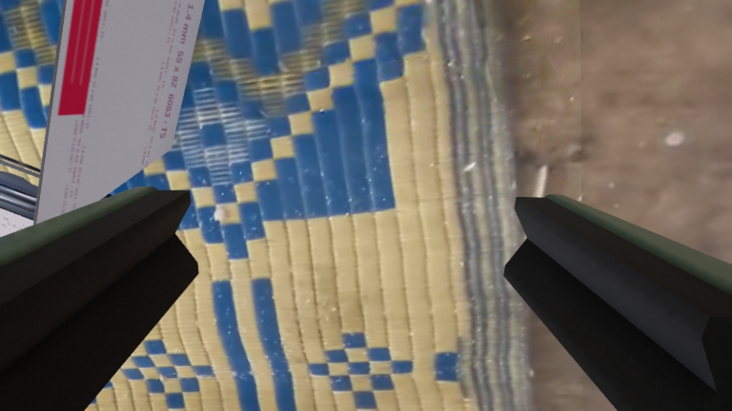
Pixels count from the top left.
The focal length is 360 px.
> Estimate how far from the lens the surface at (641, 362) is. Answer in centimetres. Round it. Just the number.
5
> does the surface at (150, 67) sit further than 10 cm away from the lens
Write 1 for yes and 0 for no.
1
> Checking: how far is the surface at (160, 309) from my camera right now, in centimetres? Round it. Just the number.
7
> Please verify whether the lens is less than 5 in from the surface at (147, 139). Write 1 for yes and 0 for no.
0
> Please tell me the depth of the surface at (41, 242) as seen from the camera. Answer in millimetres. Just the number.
53
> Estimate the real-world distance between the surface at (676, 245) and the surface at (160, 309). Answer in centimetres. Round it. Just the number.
9
